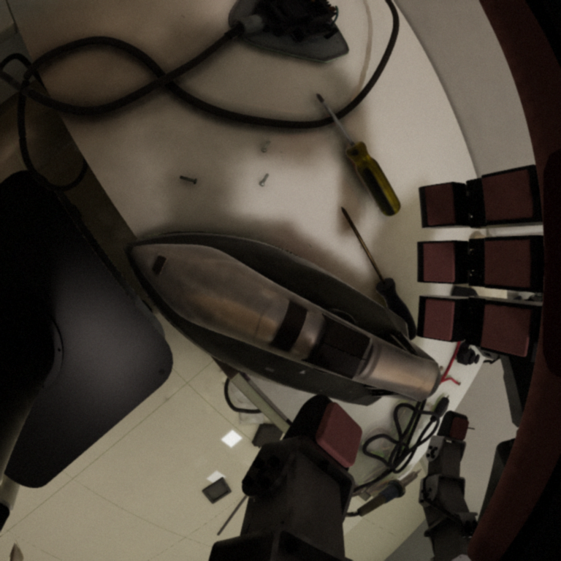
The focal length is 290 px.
(1) What is the distance between the camera and the dark handled screwdriver at (389,296)?
Solution: The image puts the dark handled screwdriver at (389,296) at a depth of 30.9 cm.
(2) What's the distance to the surface at (353,421) from the camera position?
Solution: The z-distance from the camera to the surface at (353,421) is 10.7 cm.
(3) Tell me the depth offset from the black power cord at (231,115) to the black tangled cord at (443,401).
Solution: From the camera, the black tangled cord at (443,401) is more distant than the black power cord at (231,115) by 22.0 cm.
